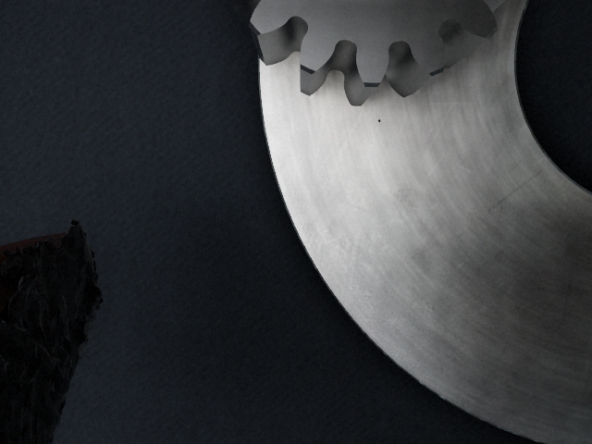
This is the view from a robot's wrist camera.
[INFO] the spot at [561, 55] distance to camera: 4.8 inches
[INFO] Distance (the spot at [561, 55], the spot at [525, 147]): 0.8 inches
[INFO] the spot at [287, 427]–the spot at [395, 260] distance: 1.5 inches
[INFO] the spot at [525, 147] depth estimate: 4.6 inches
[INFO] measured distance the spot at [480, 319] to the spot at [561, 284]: 0.6 inches
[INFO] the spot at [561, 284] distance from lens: 4.6 inches
